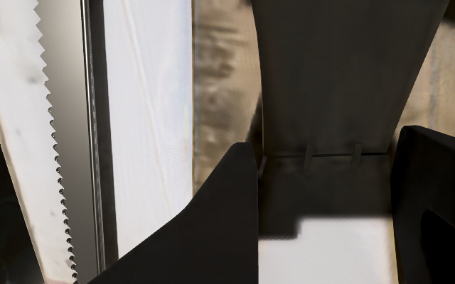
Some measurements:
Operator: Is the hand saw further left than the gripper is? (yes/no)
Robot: yes
